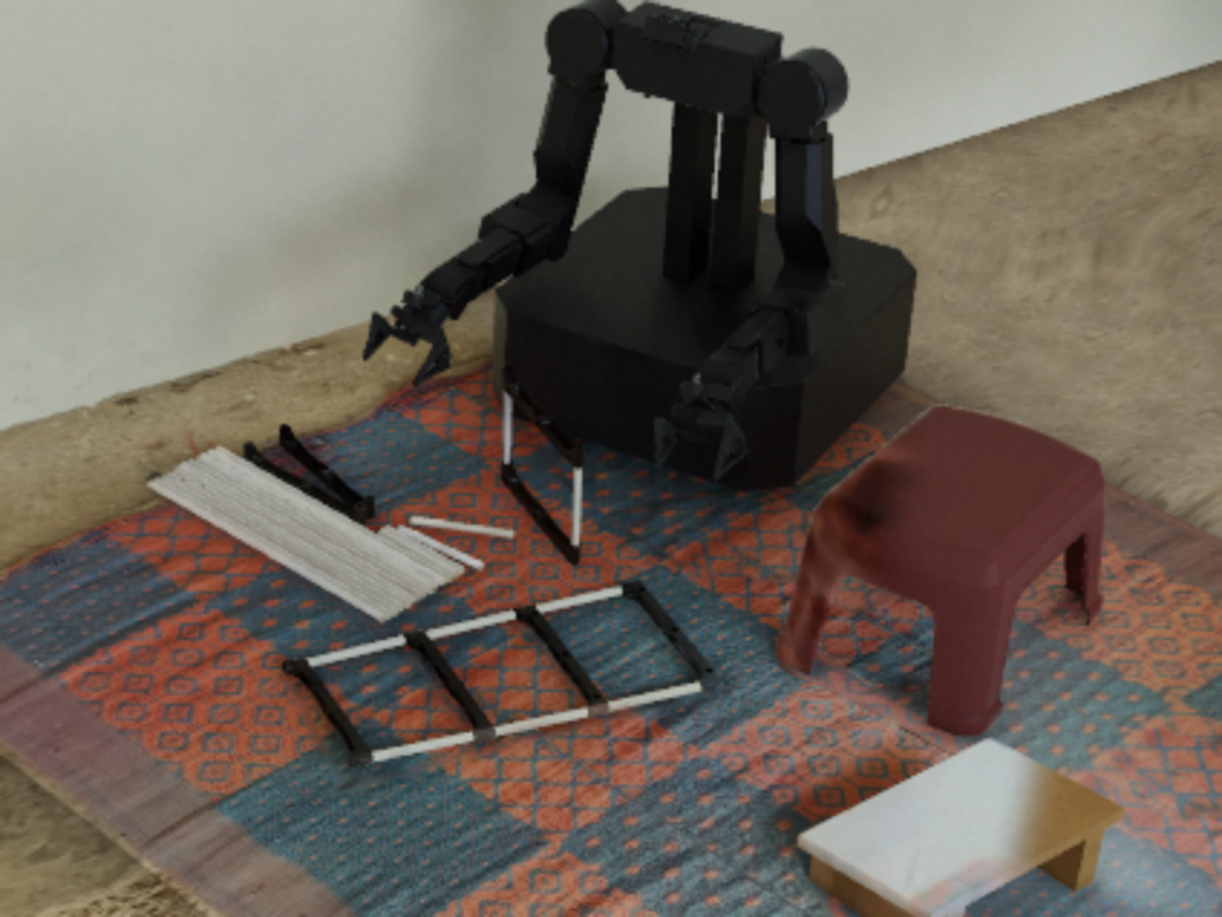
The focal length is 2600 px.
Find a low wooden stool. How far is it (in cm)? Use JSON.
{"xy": [1001, 800], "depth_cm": 366.2}
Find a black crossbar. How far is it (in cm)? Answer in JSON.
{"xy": [301, 485], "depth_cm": 448.2}
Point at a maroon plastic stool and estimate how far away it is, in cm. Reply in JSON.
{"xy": [935, 500], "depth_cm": 396.4}
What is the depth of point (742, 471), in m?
4.450
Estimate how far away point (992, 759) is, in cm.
375.0
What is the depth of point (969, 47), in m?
5.636
